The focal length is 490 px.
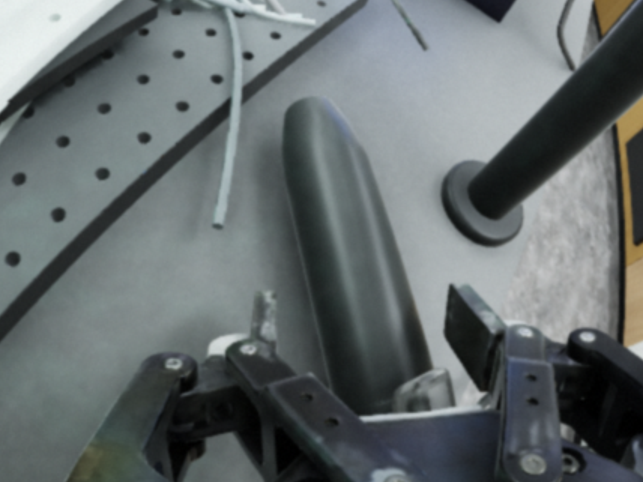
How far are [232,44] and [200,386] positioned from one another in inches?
7.21

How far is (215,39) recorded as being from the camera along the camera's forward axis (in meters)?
0.235

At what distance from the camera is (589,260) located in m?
1.712

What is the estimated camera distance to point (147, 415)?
0.091 metres

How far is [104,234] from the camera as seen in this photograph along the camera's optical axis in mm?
188

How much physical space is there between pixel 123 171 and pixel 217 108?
2.15 inches

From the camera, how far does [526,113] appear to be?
1.043ft

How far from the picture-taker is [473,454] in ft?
0.278

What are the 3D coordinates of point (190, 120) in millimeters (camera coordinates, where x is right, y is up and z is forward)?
(-58, 54, 207)

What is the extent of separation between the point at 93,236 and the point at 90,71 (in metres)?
0.084

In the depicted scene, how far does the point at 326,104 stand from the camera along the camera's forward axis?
211 millimetres

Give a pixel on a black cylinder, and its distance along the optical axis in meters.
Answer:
[374, 311], 0.166 meters

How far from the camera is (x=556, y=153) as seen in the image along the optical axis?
0.192 meters

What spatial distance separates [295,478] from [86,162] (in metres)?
0.157

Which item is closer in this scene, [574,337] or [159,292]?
[574,337]

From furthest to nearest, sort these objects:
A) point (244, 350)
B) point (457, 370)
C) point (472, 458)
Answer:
point (457, 370), point (244, 350), point (472, 458)

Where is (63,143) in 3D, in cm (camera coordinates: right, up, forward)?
(-11.2, 4.3, 18.7)

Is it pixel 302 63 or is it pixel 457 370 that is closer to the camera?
pixel 457 370
